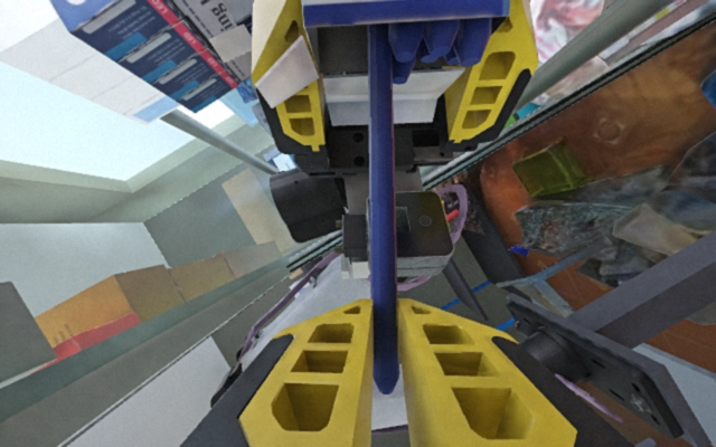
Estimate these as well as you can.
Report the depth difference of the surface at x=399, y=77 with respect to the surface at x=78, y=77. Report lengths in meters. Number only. -0.164
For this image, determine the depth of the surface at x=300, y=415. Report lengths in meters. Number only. 0.051
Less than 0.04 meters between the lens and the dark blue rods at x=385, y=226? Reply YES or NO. NO
